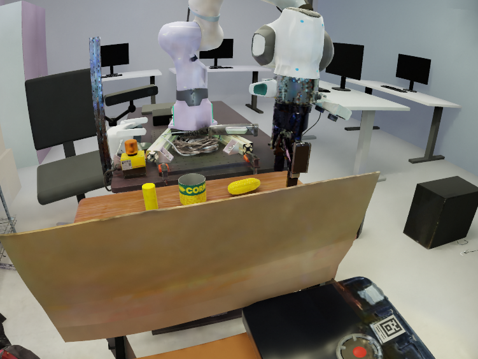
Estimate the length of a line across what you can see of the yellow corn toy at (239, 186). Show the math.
Real size ≈ 8.9 cm
Endpoints: (227, 190), (260, 181)
Apparent size = √((260 − 227)² + (190 − 181)²) = 34 px
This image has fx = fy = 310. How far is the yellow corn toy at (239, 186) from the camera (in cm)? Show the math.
Distance from the camera = focal length × real size / apparent size = 310 × 8.9 / 34 = 81.1 cm
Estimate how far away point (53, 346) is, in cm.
99.2
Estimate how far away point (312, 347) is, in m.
0.486
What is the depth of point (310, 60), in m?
0.514
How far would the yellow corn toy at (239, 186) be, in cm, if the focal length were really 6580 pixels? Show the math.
Distance from the camera = focal length × real size / apparent size = 6580 × 8.9 / 34 = 1722.4 cm
